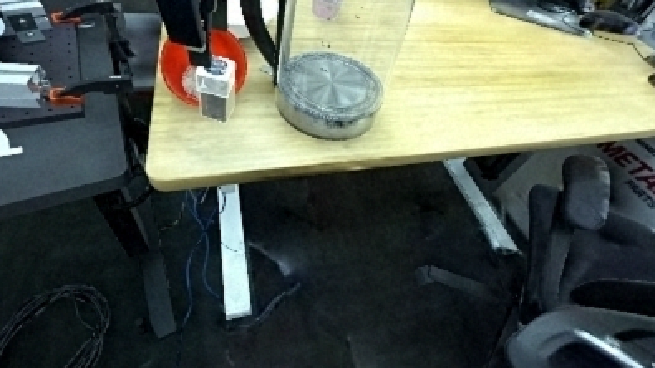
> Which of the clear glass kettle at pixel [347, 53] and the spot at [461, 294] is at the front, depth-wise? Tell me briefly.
It looks like the clear glass kettle at pixel [347, 53] is nearer.
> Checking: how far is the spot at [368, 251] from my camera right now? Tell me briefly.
Its depth is about 1222 millimetres.
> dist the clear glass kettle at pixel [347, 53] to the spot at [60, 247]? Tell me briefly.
roughly 1187 millimetres
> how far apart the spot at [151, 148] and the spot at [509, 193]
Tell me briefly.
It's about 1454 millimetres.
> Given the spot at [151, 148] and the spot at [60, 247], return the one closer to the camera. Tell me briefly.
The spot at [151, 148] is closest.
